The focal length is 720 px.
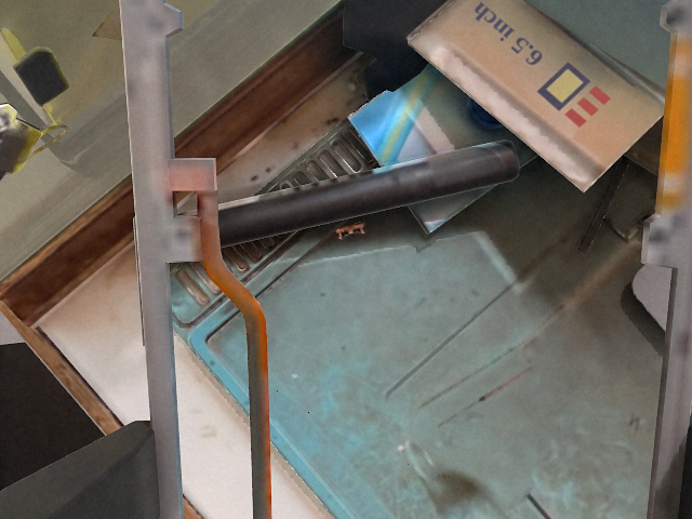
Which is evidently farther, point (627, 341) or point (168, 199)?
point (627, 341)

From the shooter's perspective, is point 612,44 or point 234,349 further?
point 234,349

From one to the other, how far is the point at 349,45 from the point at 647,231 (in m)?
0.189

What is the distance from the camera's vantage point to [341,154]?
10.93 inches

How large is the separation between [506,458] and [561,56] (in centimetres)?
15.0

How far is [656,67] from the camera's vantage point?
237 mm

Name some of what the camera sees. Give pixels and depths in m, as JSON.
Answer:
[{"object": "thin dark strip", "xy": [587, 238], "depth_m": 0.277}]

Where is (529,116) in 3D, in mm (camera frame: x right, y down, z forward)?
(64, -50, 253)

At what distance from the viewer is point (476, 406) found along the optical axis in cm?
27.3

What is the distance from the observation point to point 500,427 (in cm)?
27.3

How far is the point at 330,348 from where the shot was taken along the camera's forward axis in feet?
0.893

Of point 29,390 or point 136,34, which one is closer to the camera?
point 136,34

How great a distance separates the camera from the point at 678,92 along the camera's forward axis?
8.9cm

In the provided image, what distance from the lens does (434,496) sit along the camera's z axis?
270 millimetres

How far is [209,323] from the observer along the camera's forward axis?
267 mm

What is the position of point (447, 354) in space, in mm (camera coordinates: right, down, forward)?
(39, 36, 274)

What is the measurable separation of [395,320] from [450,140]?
0.234 ft

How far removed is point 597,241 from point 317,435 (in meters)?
0.131
